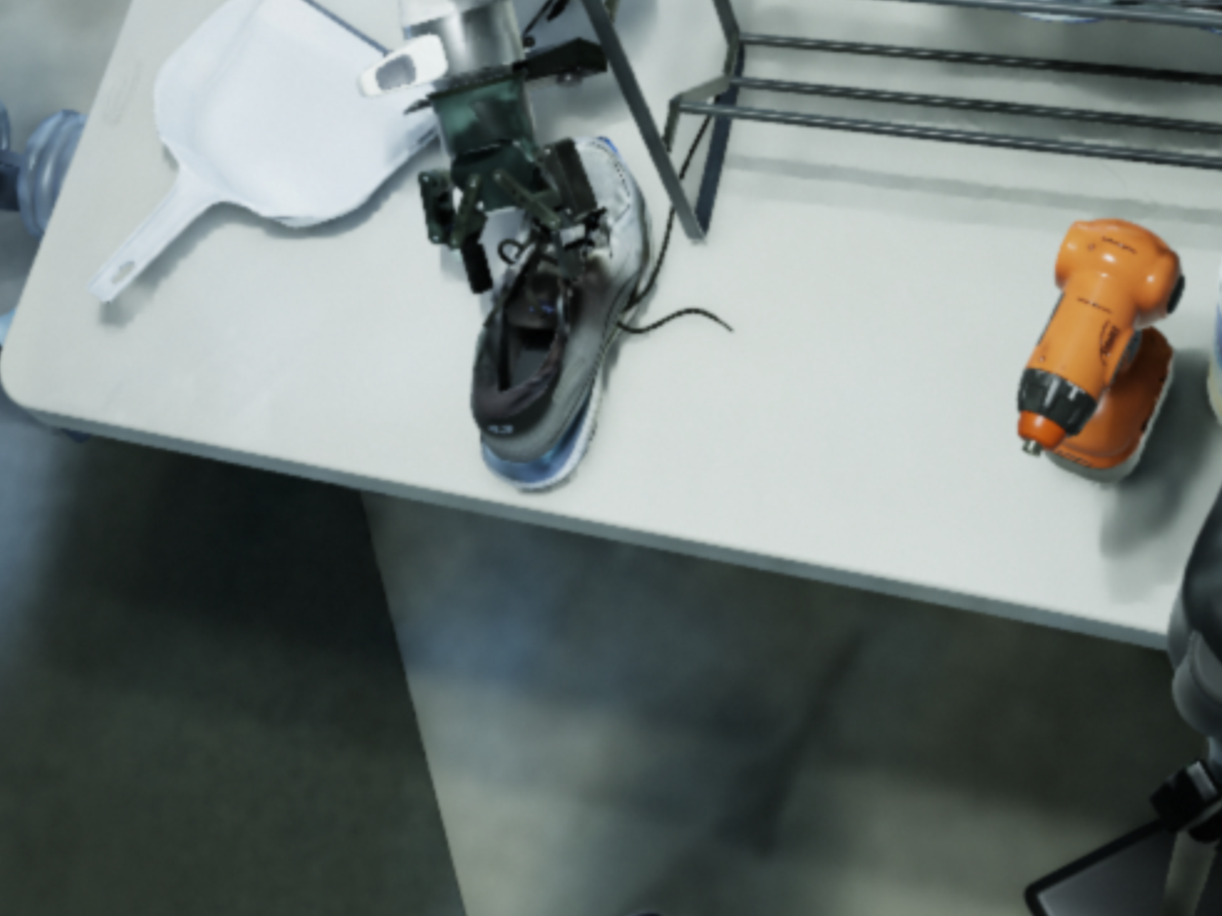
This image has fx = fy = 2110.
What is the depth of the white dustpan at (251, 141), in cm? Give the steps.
Actual span ≈ 33.0 cm
Endpoints: (90, 290), (367, 35)
Span in pixels = √((367 − 90)² + (290 − 35)²) = 377 px
Depth = focal length × actual span / span in pixels = 2110 × 33.0 / 377 = 184.7 cm
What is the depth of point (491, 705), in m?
2.465
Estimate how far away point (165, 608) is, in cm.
261.4
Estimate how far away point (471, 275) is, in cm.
165.9
